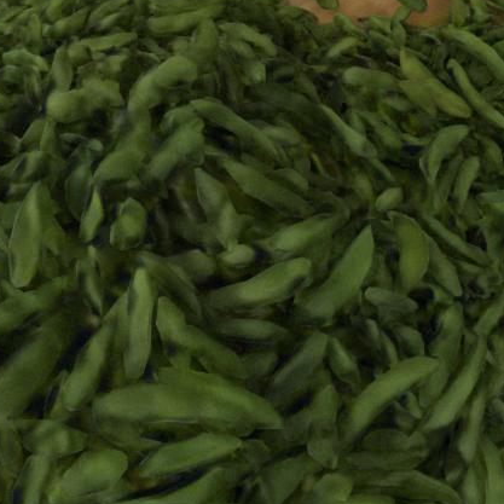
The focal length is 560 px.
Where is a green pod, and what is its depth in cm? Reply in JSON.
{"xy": [412, 239], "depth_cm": 25.1}
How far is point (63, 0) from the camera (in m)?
0.334
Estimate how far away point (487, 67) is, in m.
0.320
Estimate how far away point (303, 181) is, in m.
0.244
